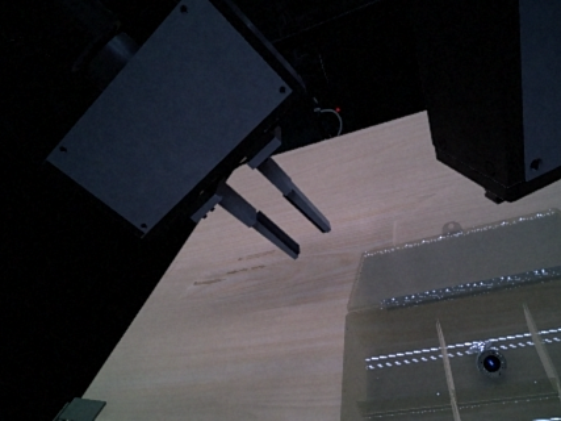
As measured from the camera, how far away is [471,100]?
0.129m

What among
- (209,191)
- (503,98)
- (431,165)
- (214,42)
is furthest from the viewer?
(431,165)

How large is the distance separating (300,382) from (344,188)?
0.298m

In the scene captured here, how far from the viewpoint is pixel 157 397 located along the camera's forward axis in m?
0.383

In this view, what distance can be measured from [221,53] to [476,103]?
161 millimetres

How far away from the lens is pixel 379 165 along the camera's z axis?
0.587 m

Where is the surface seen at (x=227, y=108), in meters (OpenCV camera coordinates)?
(-0.032, -0.062, 0.258)

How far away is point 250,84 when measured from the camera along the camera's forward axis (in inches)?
9.91

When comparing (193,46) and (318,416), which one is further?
(318,416)

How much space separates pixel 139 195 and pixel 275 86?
115 millimetres

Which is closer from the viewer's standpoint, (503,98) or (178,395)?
(503,98)

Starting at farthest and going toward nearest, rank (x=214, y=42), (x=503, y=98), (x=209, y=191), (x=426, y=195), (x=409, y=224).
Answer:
(x=426, y=195) > (x=409, y=224) > (x=209, y=191) > (x=214, y=42) > (x=503, y=98)

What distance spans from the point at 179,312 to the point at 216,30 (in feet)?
1.102

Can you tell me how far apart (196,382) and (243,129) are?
0.784ft

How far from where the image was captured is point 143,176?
0.911ft

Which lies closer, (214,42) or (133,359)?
(214,42)

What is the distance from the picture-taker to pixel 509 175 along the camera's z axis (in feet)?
0.416

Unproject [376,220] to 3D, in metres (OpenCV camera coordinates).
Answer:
(0.110, 0.011, 0.475)

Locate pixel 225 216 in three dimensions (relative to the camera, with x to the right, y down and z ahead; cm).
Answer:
(-8.4, 0.9, 65.2)

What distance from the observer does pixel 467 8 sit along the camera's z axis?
112 millimetres

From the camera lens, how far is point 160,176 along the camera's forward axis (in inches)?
10.94

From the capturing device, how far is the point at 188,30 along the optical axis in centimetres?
23.8

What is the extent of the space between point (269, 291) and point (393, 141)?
32.4 cm
